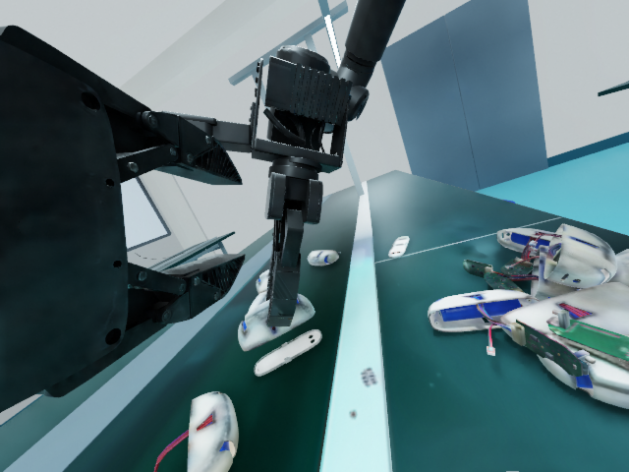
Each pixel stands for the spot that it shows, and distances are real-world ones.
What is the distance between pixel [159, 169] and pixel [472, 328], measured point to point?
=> 11.7 inches
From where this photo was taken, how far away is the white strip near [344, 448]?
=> 6.6 inches
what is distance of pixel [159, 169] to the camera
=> 4.7 inches
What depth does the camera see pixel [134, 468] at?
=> 8.6 inches
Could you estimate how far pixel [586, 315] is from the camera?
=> 6.6 inches
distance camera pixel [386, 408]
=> 7.2 inches
